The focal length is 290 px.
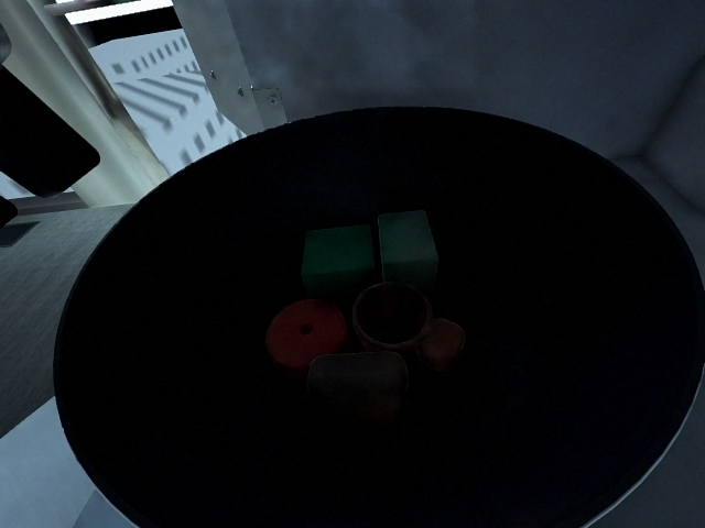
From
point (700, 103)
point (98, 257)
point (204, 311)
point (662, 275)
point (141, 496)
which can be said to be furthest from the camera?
point (700, 103)

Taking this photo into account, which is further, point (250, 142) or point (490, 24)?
point (490, 24)

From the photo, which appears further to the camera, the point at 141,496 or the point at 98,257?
the point at 98,257

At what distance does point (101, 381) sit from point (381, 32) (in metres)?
0.21

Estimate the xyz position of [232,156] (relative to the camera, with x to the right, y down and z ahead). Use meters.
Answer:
(-0.059, -0.053, 0.145)

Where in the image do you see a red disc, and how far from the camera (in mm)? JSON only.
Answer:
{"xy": [289, 341], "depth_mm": 122}

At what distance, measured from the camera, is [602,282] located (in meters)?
0.09

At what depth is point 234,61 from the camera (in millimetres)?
251

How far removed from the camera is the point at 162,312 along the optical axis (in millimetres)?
111

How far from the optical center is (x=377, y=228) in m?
0.18

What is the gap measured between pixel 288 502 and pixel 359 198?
144mm

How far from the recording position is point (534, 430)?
0.08m

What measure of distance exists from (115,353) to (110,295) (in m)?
0.02

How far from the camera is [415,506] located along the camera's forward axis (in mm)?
68

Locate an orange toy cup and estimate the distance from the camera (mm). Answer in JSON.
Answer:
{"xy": [438, 339], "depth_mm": 103}

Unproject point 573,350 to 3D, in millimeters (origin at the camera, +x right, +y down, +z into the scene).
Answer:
(67, 26, 89)

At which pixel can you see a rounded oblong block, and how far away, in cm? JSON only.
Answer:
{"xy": [376, 384], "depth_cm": 9.3}

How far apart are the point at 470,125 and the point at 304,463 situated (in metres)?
0.15

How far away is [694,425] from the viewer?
0.10m

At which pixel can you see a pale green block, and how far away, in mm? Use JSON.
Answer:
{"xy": [410, 239], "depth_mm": 126}

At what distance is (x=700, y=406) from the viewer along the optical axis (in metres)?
0.10
